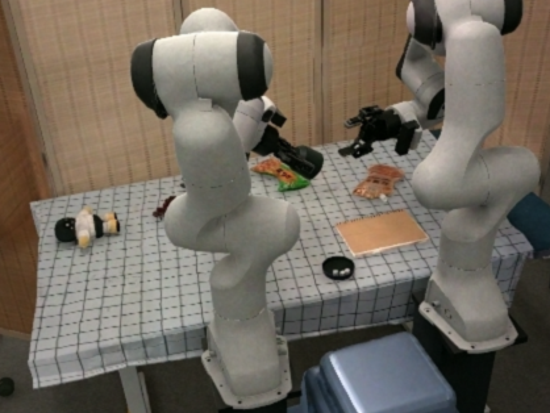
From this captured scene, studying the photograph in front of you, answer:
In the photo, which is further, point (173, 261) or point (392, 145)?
point (392, 145)

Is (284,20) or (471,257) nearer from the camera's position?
(471,257)

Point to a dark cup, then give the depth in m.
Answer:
(311, 153), 1.564 m

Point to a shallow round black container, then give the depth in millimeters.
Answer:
(341, 265), 1627 millimeters

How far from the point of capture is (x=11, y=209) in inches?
83.19

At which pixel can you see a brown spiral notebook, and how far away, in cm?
(390, 224), 175.7 cm

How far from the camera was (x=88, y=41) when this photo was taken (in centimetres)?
182.2

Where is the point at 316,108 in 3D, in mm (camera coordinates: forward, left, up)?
(2270, -145, 344)

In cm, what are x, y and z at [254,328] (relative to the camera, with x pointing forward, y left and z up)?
(128.0, 4.1, -24.2)

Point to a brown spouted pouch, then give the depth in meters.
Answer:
(384, 182), 1.920 meters

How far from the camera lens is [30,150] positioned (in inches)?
76.41

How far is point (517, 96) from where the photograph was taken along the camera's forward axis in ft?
8.156

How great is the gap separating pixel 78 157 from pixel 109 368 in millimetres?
776

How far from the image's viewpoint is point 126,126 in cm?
199.6

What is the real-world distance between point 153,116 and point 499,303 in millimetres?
1179

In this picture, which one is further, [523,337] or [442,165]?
[523,337]

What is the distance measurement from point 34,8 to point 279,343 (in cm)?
111.2

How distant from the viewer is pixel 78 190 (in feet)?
6.621

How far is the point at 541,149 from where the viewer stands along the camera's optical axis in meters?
2.610

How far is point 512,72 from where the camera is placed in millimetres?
2434

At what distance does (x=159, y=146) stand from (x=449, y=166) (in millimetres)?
1103
